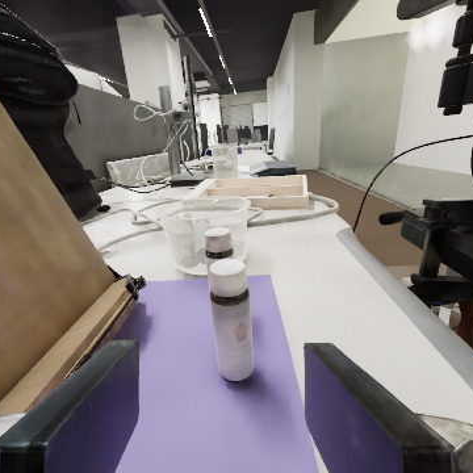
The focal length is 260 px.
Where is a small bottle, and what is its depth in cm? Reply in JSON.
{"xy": [235, 365], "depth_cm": 15.8}
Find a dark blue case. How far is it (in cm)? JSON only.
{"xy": [272, 168], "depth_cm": 83.1}
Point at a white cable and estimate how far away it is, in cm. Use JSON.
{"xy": [327, 200], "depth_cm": 55.2}
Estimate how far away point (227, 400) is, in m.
0.156
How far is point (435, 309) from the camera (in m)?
1.121
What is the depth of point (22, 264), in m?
0.177
